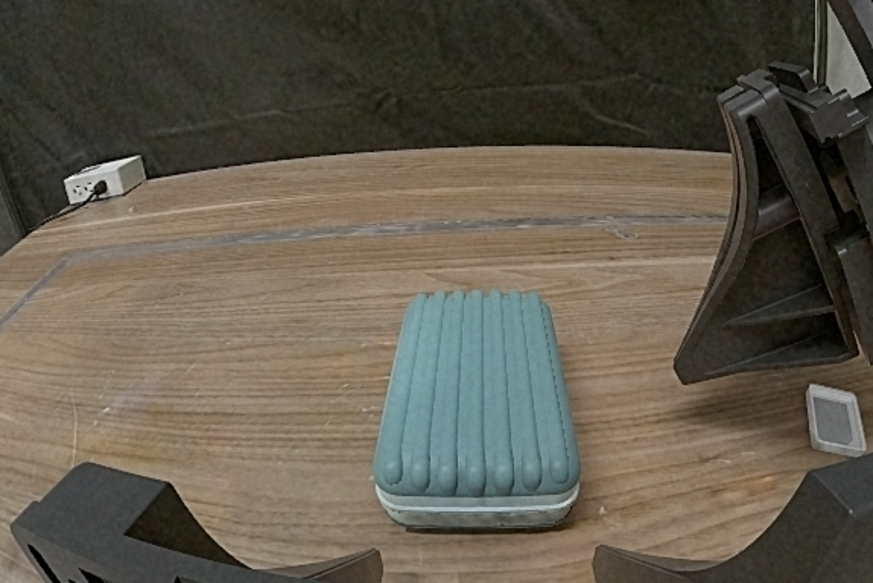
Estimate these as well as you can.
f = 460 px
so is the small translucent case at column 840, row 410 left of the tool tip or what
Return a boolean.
false
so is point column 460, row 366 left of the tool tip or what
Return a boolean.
true
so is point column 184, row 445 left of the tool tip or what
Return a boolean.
true
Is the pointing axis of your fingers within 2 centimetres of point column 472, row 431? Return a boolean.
false
